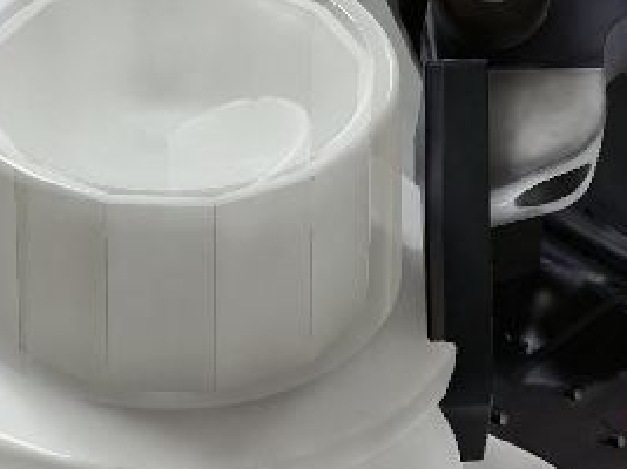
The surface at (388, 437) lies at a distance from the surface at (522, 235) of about 104.8 cm.
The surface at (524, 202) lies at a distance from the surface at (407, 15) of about 2.7 cm.
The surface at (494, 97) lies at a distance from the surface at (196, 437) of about 5.2 cm.
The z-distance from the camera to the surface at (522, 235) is 155.1 cm.
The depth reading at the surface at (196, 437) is 50.1 cm.
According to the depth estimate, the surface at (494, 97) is 52.7 cm from the camera.
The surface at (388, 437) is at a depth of 50.5 cm.
